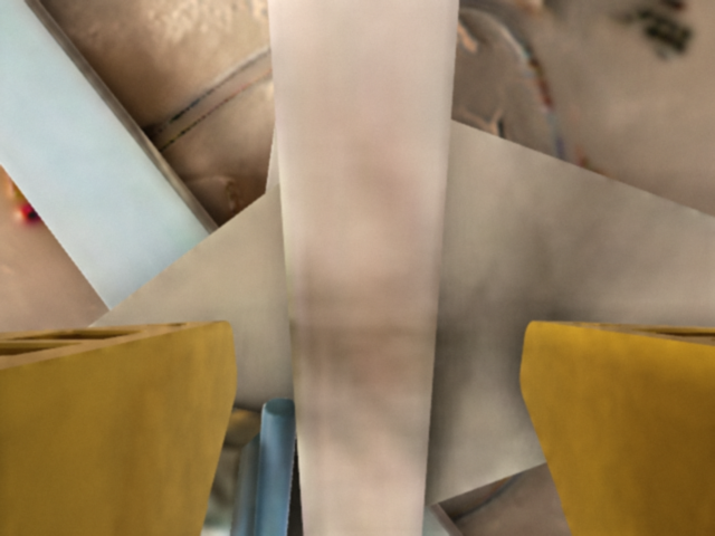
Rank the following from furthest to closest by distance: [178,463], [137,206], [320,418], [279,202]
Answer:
[137,206] → [279,202] → [320,418] → [178,463]

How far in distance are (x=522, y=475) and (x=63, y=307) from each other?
0.633 feet

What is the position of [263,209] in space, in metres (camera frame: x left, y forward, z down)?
(0.023, 0.096, -0.014)

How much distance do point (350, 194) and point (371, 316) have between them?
0.069 ft

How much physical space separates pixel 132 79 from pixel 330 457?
0.15 m

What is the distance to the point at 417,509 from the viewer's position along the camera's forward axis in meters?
0.08

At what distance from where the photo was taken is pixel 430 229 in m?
0.06

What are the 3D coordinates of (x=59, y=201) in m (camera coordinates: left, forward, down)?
(0.101, 0.132, -0.022)

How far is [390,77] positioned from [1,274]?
0.18 metres

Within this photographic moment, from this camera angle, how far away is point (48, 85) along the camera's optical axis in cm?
13.1

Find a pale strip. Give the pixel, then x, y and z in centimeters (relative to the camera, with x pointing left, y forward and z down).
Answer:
[370,75], at (-0.2, 5.5, -2.7)

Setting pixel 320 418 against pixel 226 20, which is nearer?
pixel 320 418

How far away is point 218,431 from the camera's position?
0.212 ft

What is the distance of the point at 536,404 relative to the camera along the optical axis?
0.225ft

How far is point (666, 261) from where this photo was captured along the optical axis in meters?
0.08

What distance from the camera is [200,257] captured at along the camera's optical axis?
0.323 feet

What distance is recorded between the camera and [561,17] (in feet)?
0.48

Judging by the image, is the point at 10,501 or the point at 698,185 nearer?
the point at 10,501
